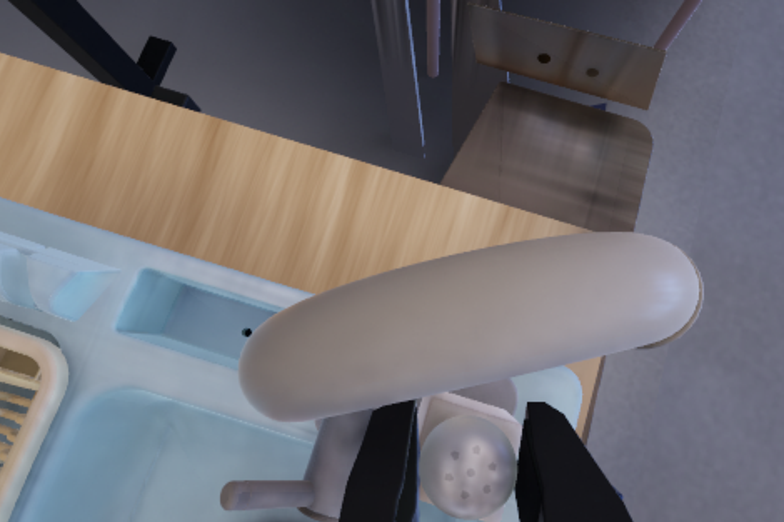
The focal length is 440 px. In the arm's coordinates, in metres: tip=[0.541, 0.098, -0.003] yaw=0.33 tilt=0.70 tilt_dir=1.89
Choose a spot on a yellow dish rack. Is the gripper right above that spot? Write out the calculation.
Yellow dish rack: pixel (4, 352)
Going straight down, the gripper lands at: (464, 432)
Offset right in the image ≈ -0.248 m
Offset up in the image ≈ 0.030 m
Image right, in the arm's axes = (cos(yaw), sin(yaw)) = (cos(0.33), sin(0.33)) = (0.946, 0.324)
Image up, in the arm's axes = (-sin(yaw), cos(yaw)) = (-0.324, 0.946)
Move = offset right × image right + offset up × image up = -0.248 × (0.946, 0.324) + 0.030 × (-0.324, 0.946) = (-0.244, -0.052) m
Goal = tip + move = (0.541, 0.098) + (-0.244, -0.052) = (0.297, 0.046) m
Distance to move = √((-0.244)² + (-0.052)²) = 0.249 m
Lined up (within 0.02 m)? 0.249 ≥ 0.02, so no
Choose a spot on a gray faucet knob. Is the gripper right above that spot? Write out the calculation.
Gray faucet knob: pixel (306, 496)
Going straight down, the gripper lands at: (464, 432)
Offset right in the image ≈ -0.054 m
Offset up in the image ≈ -0.024 m
Image right, in the arm's axes = (cos(yaw), sin(yaw)) = (cos(0.33), sin(0.33)) = (0.946, 0.324)
Image up, in the arm's axes = (-sin(yaw), cos(yaw)) = (-0.324, 0.946)
Move = offset right × image right + offset up × image up = -0.054 × (0.946, 0.324) + (-0.024) × (-0.324, 0.946) = (-0.043, -0.040) m
Goal = tip + move = (0.541, 0.098) + (-0.043, -0.040) = (0.498, 0.058) m
Distance to move = √((-0.043)² + (-0.040)²) = 0.059 m
Lined up (within 0.02 m)? 0.059 ≥ 0.02, so no
